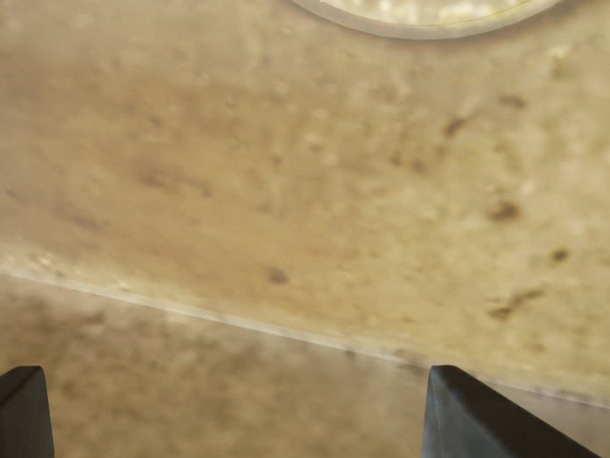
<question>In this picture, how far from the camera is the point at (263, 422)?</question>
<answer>approx. 26.2 cm</answer>
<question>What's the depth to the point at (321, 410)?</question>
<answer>approx. 26.6 cm</answer>
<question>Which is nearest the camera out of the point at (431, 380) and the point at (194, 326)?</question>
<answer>the point at (431, 380)</answer>
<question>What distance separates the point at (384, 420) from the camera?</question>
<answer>approx. 26.4 cm</answer>
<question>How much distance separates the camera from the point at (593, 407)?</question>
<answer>approx. 27.1 cm</answer>
